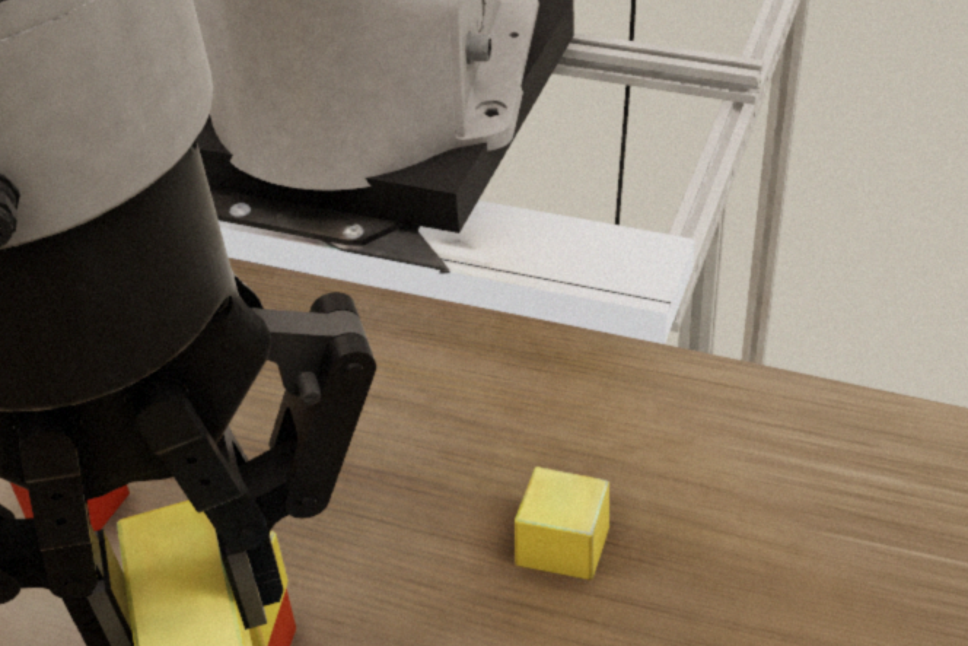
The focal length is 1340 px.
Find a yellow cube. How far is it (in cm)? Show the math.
Pixel: (575, 527)
Opposite edges: (552, 572), (571, 473)
Apparent span = sqrt((571 - 552)^2 + (572 - 473)^2) = 101 px
Actual span ≈ 3.9 cm
Depth = focal length * actual span / apparent span = 1340 * 3.9 / 101 = 51.7 cm
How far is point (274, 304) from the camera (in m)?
0.636
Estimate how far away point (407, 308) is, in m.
0.633
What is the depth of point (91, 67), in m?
0.232
